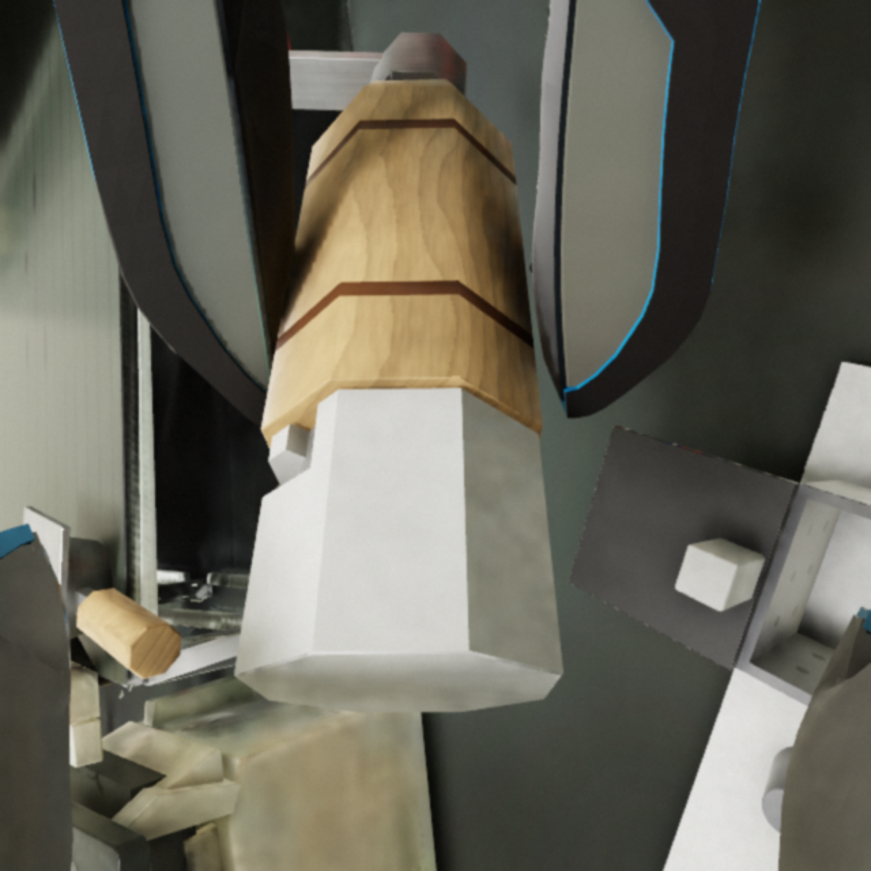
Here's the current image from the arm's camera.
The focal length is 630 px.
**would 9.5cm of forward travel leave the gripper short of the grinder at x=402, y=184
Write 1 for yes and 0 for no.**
0

